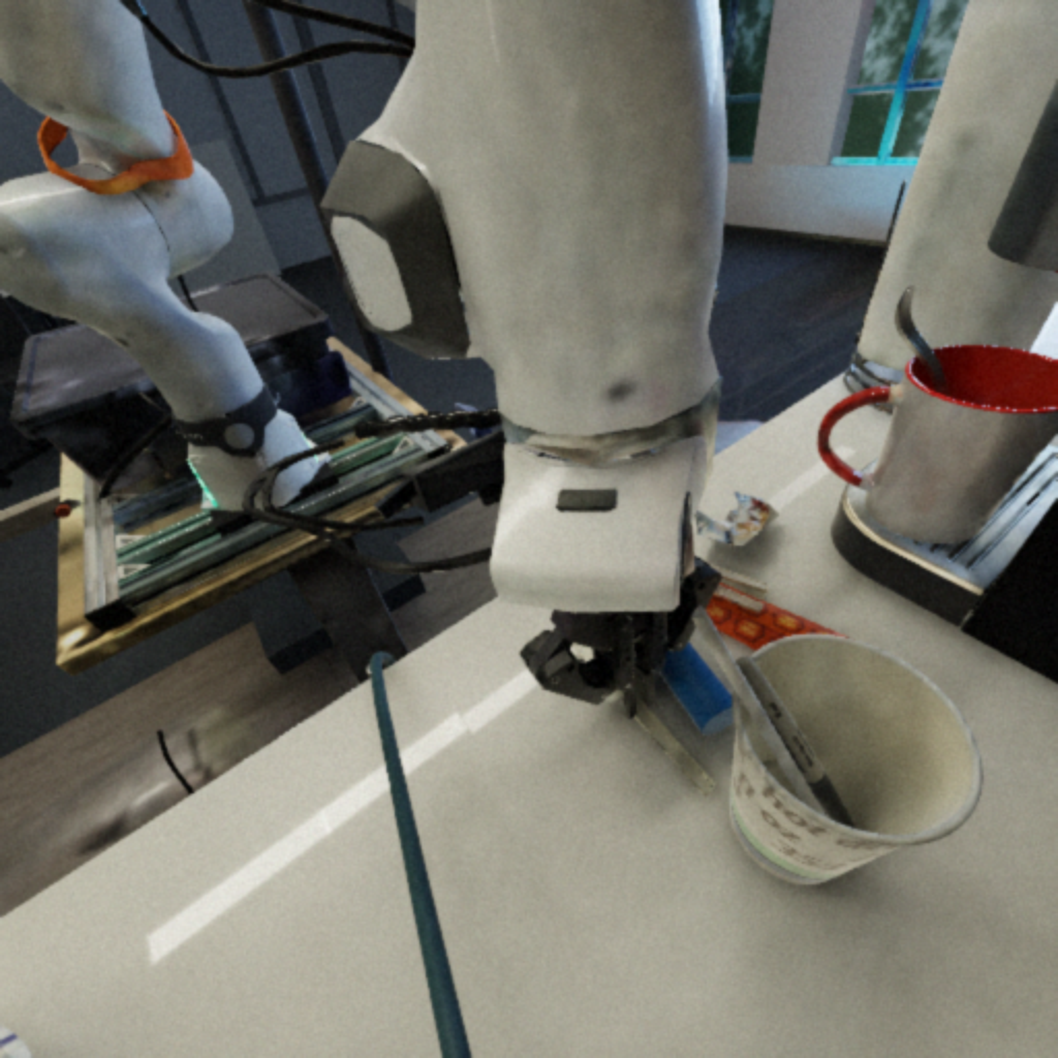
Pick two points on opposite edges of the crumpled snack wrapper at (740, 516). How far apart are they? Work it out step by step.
Actual span ~ 6.4 cm
Opposite edges: (701, 537), (768, 503)
Apparent span = sqrt((768 - 701)**2 + (537 - 503)**2) = 75 px
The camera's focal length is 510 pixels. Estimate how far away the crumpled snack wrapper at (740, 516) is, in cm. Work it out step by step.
Depth = focal length * actual span / apparent span = 510 * 6.4 / 75 = 43.5 cm
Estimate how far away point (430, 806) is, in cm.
31.5
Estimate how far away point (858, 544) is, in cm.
39.4
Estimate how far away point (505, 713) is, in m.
0.355
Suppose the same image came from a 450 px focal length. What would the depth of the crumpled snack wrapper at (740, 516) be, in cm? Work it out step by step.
Depth = focal length * actual span / apparent span = 450 * 6.4 / 75 = 38.4 cm
